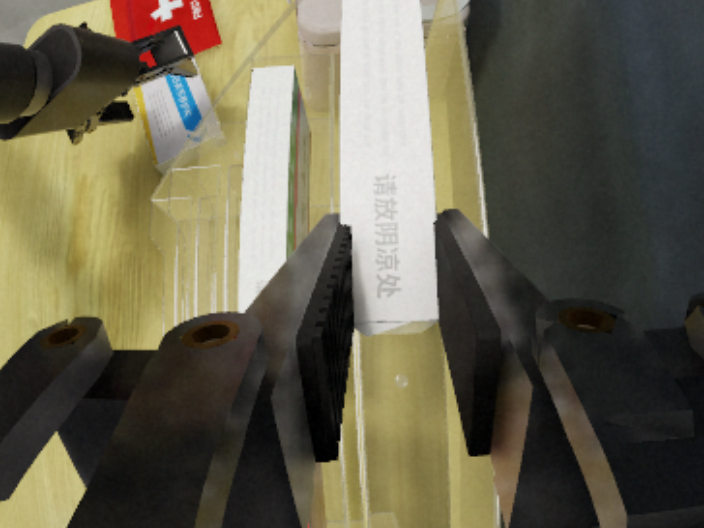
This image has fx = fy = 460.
Prompt: Depth of the point at (4, 24) from the viewer? Use millimetres. Digits only.
Response: 626

Prompt: For this image, determine the depth of the point at (358, 29). Use millimetres. Digits only.
Response: 115

Prompt: Depth of the point at (418, 190) from the viewer? Use millimetres. Digits only.
Response: 105

Prompt: Between the point at (51, 260) and the point at (364, 304), how far is it? Use millimetres. Digits only.
Response: 504

Prompt: Who is nearer to the camera, the point at (93, 246) or the point at (364, 304)?
Response: point at (364, 304)

